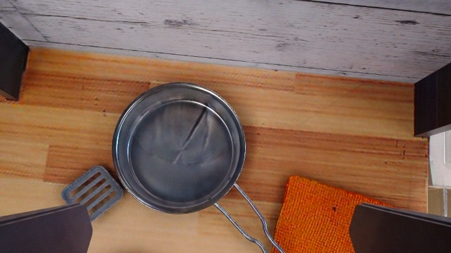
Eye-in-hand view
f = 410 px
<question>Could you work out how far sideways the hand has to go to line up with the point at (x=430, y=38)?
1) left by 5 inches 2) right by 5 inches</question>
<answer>2</answer>
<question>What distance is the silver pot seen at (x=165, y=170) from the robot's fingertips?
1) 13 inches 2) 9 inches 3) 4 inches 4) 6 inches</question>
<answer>2</answer>
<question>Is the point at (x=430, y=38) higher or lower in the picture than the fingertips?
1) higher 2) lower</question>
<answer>1</answer>
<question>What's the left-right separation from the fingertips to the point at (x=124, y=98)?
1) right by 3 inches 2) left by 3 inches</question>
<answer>2</answer>
